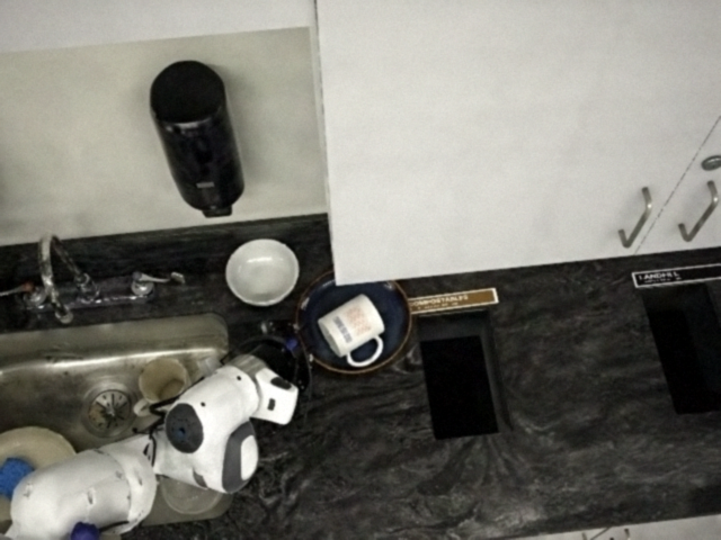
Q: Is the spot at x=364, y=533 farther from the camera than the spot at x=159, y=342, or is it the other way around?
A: That's the spot at x=159, y=342.
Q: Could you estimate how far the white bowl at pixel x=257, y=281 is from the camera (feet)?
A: Estimated at 5.3 ft.
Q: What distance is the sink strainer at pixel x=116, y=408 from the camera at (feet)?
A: Somewhere near 5.6 ft.
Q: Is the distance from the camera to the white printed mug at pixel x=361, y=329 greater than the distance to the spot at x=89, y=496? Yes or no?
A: yes
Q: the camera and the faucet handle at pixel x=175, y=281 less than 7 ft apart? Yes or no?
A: yes
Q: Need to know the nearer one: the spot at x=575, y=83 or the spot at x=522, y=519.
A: The spot at x=575, y=83 is the nearer one.
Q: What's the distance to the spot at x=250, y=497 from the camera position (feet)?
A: The depth is 4.7 ft.
